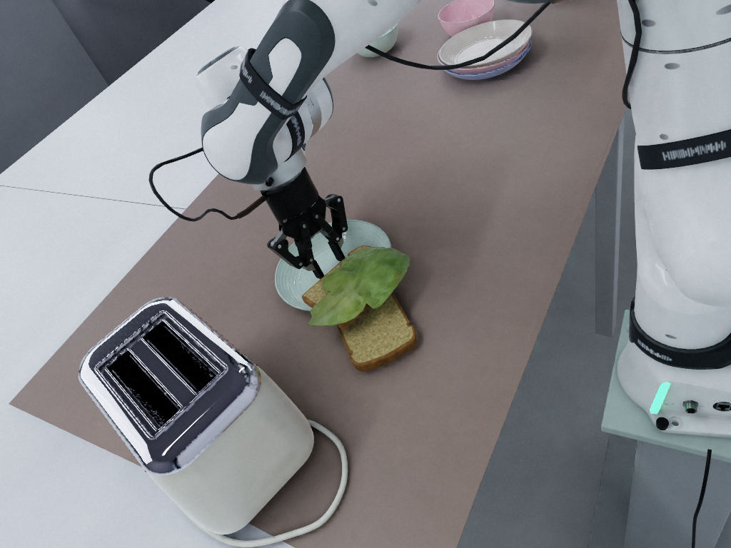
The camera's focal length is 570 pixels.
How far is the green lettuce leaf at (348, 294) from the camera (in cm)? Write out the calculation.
Real span: about 17.2 cm
Endpoints: (314, 326), (398, 250)
Apparent span = sqrt((398 - 314)^2 + (326 - 250)^2) = 113 px
Distance = focal length * real span / apparent span = 570 * 17.2 / 113 = 86.8 cm
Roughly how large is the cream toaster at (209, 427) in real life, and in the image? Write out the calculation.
Real span: about 28.7 cm
Endpoints: (112, 330), (276, 493)
Apparent span = sqrt((276 - 112)^2 + (493 - 330)^2) = 231 px
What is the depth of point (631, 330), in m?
0.731
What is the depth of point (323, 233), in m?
0.900
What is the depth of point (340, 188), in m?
1.106
